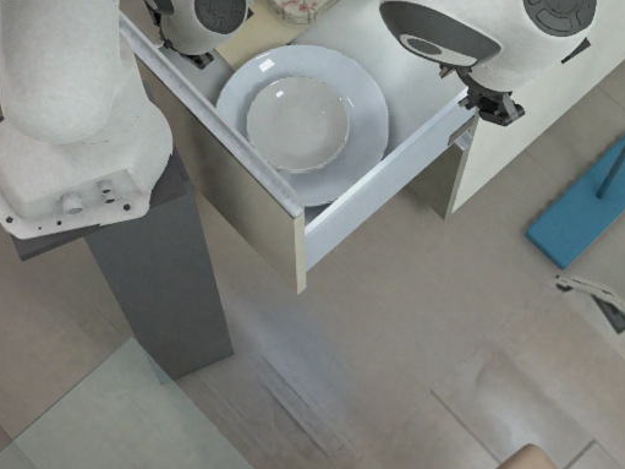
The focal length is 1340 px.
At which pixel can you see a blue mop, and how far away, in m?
[586, 206], 2.448 m

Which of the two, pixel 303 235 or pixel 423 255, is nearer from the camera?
pixel 303 235

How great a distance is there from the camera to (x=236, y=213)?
74.55 inches

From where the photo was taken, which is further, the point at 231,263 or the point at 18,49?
the point at 231,263

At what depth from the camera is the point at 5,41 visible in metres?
1.192

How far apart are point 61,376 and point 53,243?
35.90 inches

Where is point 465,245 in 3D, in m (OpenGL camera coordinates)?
(0.282, -0.020, -2.458)

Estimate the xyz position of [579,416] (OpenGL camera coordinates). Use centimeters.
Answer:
(47.2, -32.2, -235.7)

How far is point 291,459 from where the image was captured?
233.5cm

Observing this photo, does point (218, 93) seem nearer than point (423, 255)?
Yes

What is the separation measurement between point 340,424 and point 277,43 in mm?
705

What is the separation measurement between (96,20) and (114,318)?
1274 mm

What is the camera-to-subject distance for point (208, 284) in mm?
1956

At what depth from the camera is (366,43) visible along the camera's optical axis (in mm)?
2056

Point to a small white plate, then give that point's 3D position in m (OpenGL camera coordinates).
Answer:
(283, 120), at (-0.044, 0.169, -1.985)

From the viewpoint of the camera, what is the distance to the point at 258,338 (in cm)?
240.4

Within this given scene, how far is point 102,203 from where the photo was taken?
5.012 feet

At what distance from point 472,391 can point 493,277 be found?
216 mm

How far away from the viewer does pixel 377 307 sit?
242.1 cm
